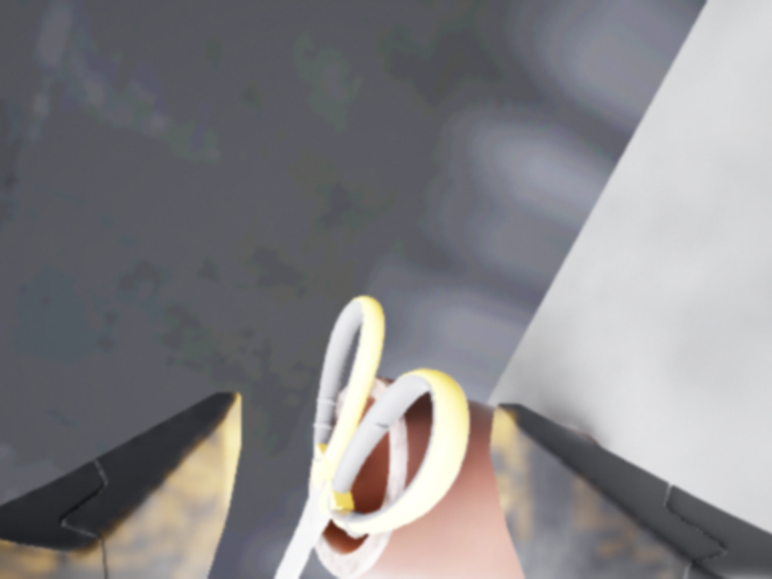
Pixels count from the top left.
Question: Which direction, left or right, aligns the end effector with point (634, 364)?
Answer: right

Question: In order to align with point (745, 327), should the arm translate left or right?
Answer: right

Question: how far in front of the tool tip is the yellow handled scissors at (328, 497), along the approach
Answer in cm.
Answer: 10.7 cm

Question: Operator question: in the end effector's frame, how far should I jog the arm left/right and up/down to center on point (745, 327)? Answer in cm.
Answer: 15.2 cm right; 2.6 cm down

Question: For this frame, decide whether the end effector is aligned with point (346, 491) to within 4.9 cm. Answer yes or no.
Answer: no

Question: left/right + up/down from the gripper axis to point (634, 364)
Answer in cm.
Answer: 12.9 cm right; 5.7 cm down

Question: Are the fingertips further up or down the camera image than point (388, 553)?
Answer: up

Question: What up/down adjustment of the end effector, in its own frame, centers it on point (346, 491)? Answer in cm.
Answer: 9.1 cm down

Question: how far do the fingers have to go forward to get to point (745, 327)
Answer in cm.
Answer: 12.4 cm

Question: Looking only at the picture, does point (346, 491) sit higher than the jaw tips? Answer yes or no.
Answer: no

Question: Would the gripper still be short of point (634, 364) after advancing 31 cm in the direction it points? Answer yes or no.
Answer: no

